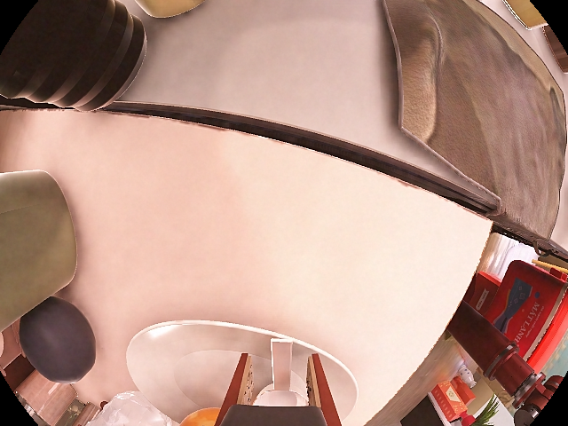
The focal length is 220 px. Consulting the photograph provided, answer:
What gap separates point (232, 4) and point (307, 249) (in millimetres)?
160

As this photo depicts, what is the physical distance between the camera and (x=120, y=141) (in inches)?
4.34

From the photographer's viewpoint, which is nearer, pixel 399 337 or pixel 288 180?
pixel 288 180

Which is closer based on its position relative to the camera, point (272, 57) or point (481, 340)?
point (272, 57)

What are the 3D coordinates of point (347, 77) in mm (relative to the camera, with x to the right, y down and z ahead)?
(35, -75, 105)

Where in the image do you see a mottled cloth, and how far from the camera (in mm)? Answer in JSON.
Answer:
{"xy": [498, 107], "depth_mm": 100}

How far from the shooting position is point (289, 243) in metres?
0.122

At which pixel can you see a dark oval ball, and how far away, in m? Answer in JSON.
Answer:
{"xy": [58, 328], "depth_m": 0.093}

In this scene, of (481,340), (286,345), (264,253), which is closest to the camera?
(286,345)

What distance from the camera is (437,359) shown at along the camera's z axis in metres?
1.184

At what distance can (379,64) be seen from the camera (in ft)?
0.336

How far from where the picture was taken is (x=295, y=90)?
0.107 meters

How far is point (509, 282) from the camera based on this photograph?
67.0 cm

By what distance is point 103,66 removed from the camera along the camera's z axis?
0.069 meters

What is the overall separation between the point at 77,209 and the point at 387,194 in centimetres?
21.5

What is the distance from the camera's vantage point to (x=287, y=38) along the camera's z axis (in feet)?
0.329

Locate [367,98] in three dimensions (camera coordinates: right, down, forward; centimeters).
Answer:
(4.7, -6.4, 10.7)

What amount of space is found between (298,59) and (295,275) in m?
0.123

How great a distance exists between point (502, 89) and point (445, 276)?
158 millimetres
